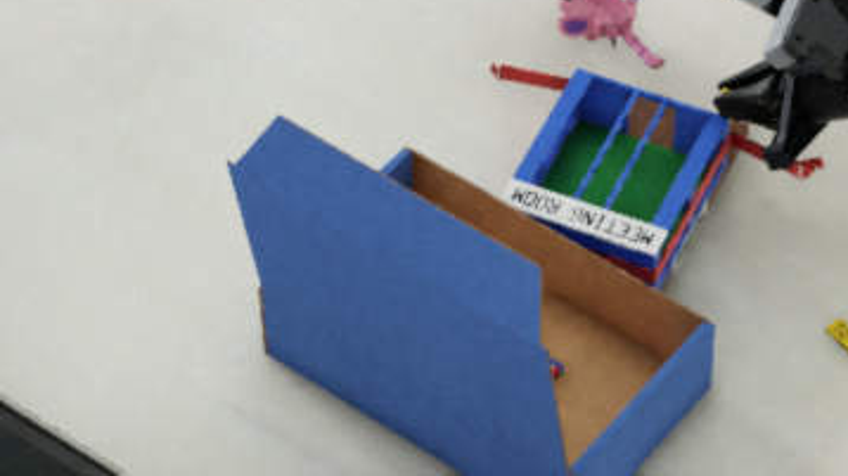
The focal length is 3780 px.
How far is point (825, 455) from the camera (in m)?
2.946
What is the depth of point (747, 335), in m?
3.024
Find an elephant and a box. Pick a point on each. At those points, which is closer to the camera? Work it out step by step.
Elephant: at (588, 10), depth: about 318.3 cm
Box: at (354, 311), depth: about 284.4 cm
Depths: 284.4 < 318.3
Answer: box
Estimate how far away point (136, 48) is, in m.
3.208
